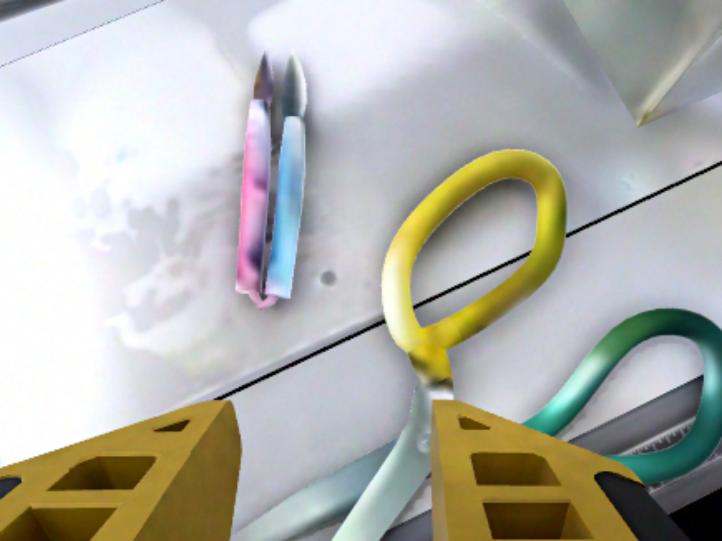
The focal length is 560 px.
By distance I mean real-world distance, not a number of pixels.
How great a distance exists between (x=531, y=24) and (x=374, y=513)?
0.23m

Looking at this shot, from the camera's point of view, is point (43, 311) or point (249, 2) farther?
point (249, 2)

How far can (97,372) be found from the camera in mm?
233

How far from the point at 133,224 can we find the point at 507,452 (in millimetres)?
212

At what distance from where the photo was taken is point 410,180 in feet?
0.81

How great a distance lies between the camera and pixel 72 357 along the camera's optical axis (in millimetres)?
235

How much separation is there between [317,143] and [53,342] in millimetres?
139

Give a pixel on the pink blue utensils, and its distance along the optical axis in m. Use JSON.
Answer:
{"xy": [254, 226], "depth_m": 0.234}

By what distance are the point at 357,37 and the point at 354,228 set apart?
9.1 centimetres

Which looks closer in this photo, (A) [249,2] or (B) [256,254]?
(B) [256,254]

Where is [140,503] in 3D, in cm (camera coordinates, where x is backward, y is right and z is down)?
(-6.6, -2.6, 2.8)

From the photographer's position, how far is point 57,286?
24.2 cm

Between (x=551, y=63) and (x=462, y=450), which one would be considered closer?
(x=462, y=450)

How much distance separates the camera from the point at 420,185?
245mm

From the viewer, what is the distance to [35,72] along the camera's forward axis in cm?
26.7

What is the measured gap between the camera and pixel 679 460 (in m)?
0.20

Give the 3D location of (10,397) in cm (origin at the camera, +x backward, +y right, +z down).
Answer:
(-23.2, -14.2, 5.2)

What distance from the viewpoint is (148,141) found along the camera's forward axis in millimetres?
256
